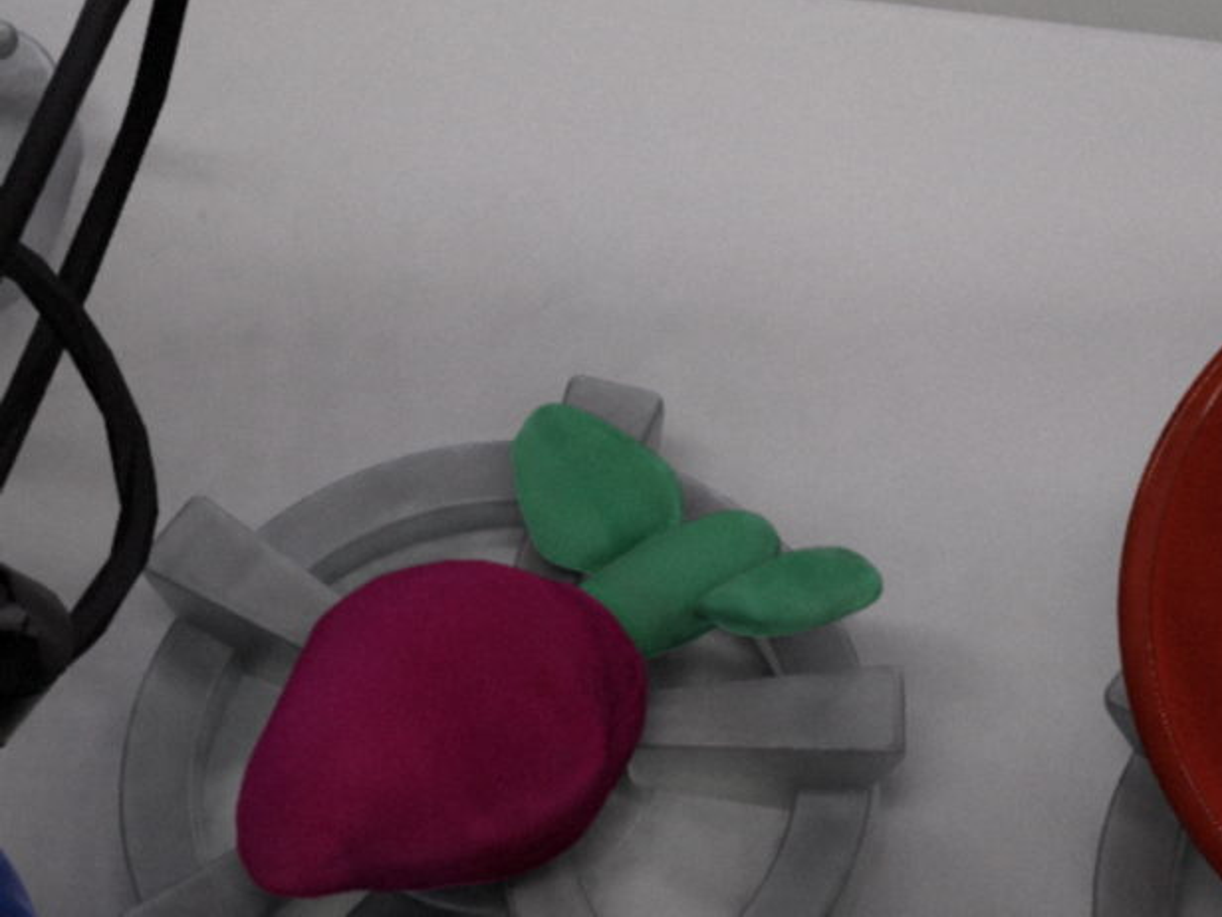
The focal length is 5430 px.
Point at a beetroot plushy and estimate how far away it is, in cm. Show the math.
Location: (399, 779)
Endpoints: (432, 561), (615, 787)
Apparent size = √((615 - 432)² + (787 - 561)²) = 291 px
Real size ≈ 4.9 cm
Depth = focal length · real size / apparent size = 5430 · 4.9 / 291 = 91.4 cm
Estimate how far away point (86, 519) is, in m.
0.980
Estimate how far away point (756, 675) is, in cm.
94.9
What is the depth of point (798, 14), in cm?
102.9
